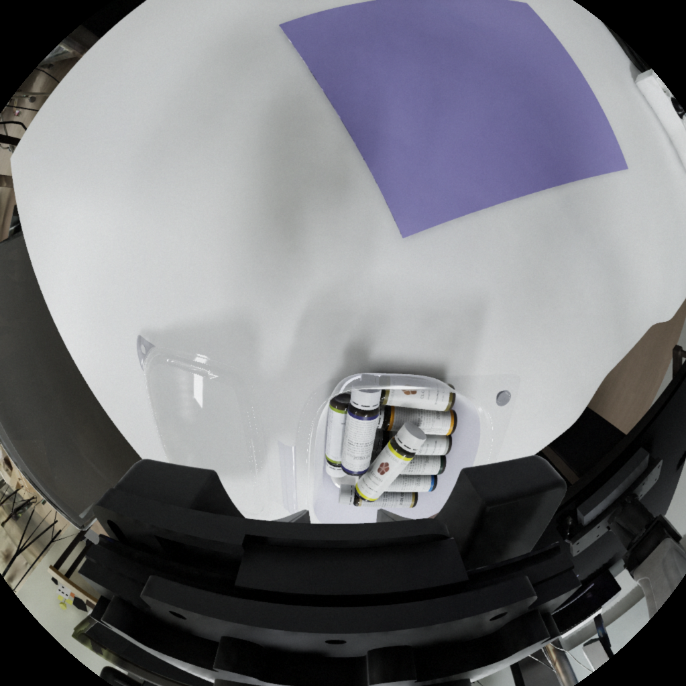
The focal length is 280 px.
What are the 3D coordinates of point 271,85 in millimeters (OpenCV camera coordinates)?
(-62, -224, 171)

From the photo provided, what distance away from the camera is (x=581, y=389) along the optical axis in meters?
0.244

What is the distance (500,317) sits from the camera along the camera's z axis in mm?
224

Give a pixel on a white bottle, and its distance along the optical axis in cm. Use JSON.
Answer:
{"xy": [365, 432], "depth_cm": 20.0}

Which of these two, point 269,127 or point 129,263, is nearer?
point 269,127

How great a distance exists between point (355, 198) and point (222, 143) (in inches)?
5.02

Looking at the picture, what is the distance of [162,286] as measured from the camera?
21.9cm

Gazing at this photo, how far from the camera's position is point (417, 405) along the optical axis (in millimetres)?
216

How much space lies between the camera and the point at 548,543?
291mm

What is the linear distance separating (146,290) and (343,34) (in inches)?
12.03

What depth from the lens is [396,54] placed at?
6.21 inches

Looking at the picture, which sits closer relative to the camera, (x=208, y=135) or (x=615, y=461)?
(x=208, y=135)

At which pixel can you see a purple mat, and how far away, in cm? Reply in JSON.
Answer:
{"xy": [491, 122], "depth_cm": 17.5}

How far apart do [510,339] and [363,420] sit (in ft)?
0.506

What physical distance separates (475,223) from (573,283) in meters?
0.126

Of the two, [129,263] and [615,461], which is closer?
[129,263]

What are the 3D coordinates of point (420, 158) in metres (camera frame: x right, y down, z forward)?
(0.062, -0.147, 0.188)

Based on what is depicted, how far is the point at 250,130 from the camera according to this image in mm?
183

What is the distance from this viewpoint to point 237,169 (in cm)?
19.3
